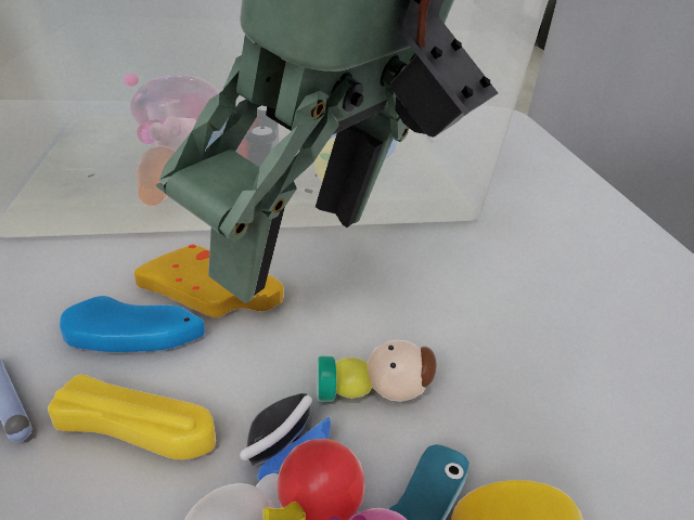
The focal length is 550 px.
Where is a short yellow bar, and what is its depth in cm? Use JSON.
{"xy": [111, 415], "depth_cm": 21.7}
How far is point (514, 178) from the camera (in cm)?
46.5
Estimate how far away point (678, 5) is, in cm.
88.9
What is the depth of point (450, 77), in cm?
17.5
